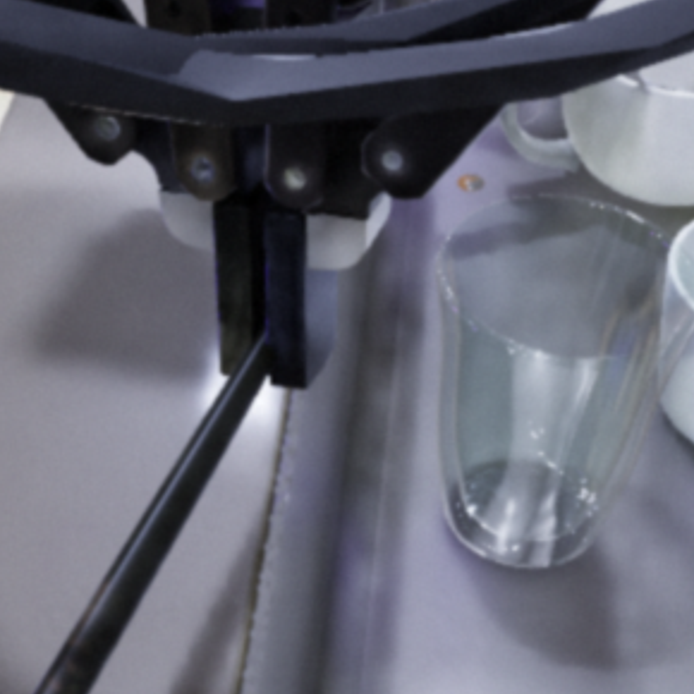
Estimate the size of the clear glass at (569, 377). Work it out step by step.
Physical size ≈ 12.9 cm
Edge pixels: (569, 196), (569, 559)
Size in the image = 559 − 196 = 363 px
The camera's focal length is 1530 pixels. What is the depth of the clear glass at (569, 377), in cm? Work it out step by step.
Distance from the camera = focal length × physical size / size in the image = 1530 × 12.9 / 363 = 54.4 cm
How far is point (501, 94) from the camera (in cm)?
12.4
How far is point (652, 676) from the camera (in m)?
0.53
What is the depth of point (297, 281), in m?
0.28
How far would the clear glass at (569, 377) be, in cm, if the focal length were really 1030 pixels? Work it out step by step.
Distance from the camera = focal length × physical size / size in the image = 1030 × 12.9 / 363 = 36.6 cm
